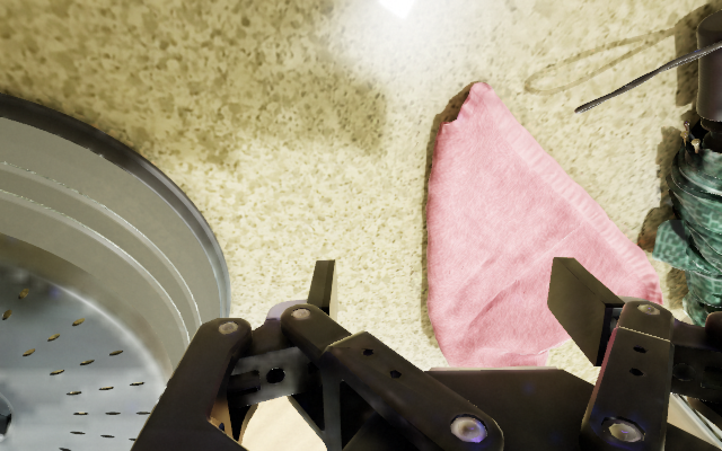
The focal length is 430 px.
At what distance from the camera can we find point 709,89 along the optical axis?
0.263m

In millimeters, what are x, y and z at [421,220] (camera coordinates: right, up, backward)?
(42, 4, -302)

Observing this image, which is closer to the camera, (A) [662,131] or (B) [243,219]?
(B) [243,219]

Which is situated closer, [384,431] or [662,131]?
[384,431]

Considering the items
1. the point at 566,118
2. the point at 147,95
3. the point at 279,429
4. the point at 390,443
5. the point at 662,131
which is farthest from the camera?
the point at 279,429

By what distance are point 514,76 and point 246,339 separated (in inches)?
8.88

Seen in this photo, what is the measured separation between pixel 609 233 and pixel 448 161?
168mm

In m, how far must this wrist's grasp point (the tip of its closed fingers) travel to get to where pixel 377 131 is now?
0.116

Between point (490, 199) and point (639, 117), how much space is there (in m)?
0.115

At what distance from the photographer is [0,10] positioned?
0.633ft

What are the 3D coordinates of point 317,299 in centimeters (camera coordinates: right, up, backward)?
(-1.3, -2.2, -12.9)

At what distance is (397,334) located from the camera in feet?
1.185

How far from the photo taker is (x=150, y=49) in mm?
213

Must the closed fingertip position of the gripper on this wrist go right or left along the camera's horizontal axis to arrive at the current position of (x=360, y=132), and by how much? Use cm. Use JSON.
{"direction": "left", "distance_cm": 3.1}

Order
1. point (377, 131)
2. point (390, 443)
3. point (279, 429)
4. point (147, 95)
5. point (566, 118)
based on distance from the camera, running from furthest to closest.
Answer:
point (279, 429) → point (566, 118) → point (377, 131) → point (147, 95) → point (390, 443)

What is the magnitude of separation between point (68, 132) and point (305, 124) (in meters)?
0.120

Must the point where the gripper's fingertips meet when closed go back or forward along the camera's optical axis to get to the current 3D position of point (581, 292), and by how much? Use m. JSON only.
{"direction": "back", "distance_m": 0.035}

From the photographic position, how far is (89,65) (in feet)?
0.694

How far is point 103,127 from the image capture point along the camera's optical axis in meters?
0.228

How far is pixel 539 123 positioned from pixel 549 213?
0.230 feet

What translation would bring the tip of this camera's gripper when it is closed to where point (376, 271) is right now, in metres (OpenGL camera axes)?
(-0.019, -0.016, -0.146)

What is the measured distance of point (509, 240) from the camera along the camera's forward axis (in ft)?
1.027

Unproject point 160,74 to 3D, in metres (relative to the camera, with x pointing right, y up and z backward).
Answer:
(-0.102, 0.077, -0.220)

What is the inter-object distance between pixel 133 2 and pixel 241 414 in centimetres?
19.2

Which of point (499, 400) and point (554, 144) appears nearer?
point (499, 400)

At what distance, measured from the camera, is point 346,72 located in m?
0.237

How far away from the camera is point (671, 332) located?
107mm
